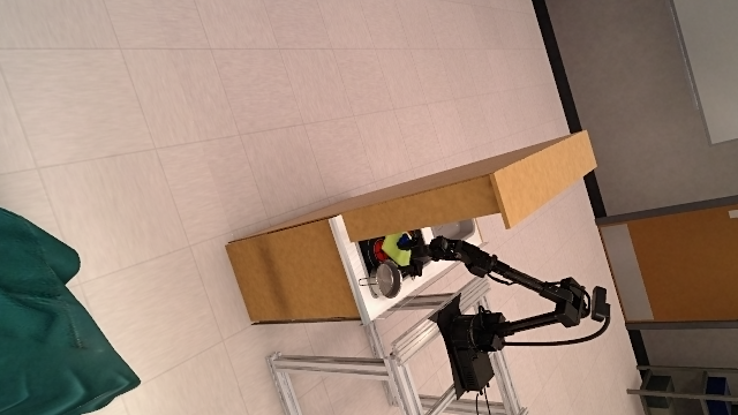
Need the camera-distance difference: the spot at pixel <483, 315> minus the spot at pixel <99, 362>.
Looks like 0.6 ft.
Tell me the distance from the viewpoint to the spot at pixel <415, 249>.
3.6 ft.
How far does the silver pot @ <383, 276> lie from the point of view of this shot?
Approximately 4.0 ft.
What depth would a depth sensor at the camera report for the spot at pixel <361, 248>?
It's about 3.9 ft away.
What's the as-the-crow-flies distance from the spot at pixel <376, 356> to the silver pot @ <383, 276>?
Approximately 2.6 ft.
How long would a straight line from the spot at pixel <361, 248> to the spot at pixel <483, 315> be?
It comes to 1.3 ft.
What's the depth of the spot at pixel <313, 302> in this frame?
Looks like 4.2 ft.
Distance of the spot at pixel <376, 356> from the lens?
It's about 6.2 ft away.
